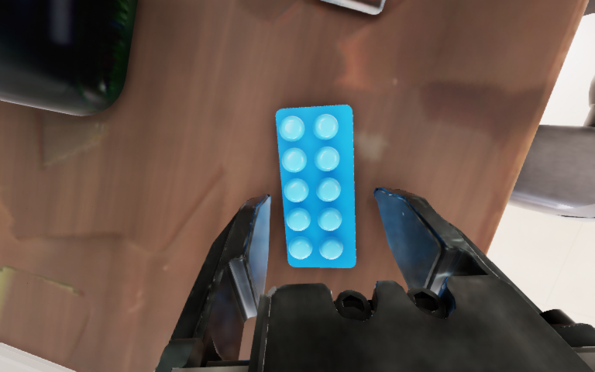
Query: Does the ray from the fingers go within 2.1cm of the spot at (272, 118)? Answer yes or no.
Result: No
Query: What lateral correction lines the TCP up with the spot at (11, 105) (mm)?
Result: About 171mm to the left.
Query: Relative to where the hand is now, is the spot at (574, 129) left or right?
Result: Hmm, right.
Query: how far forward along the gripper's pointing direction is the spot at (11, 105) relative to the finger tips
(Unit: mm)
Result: Something like 29mm.
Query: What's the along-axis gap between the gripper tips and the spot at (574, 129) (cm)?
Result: Estimated 11.6cm.
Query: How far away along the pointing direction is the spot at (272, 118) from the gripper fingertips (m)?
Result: 0.025m in the pointing direction.
